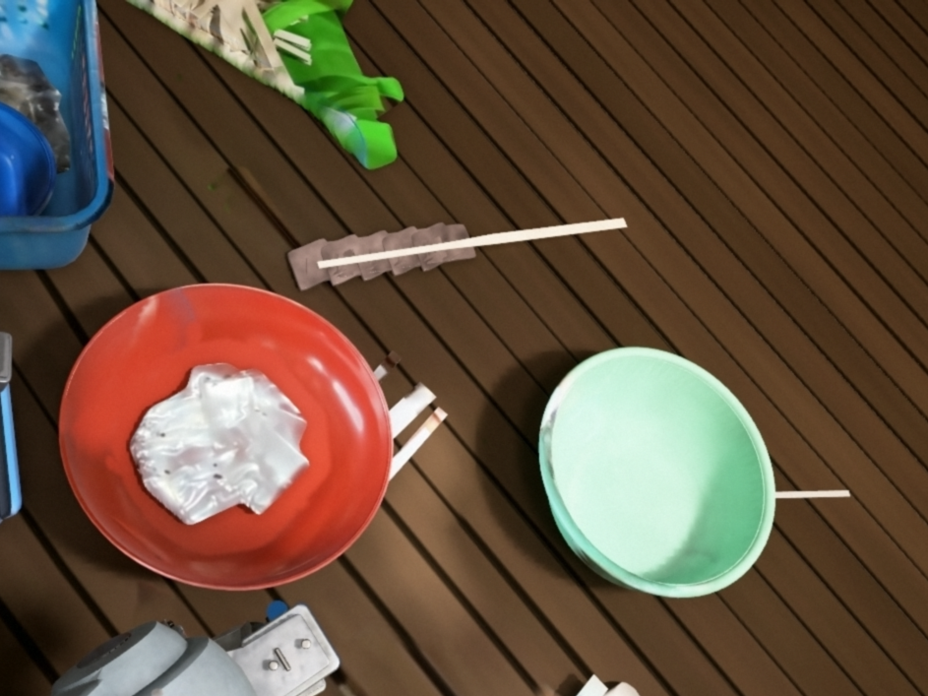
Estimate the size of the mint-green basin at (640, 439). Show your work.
True size ≈ 26.9 cm
Opposite edges: (621, 347), (692, 596)
Size in the image = sqrt((692 - 621)^2 + (596 - 347)^2) = 259 px
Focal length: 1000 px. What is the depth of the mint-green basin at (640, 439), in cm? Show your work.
Distance from the camera = focal length * true size / size in the image = 1000 * 26.9 / 259 = 103.9 cm
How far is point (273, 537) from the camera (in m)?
0.941
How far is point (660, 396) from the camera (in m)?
1.119
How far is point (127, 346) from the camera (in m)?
0.920
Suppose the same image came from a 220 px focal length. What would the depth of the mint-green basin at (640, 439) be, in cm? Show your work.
Distance from the camera = focal length * true size / size in the image = 220 * 26.9 / 259 = 22.8 cm
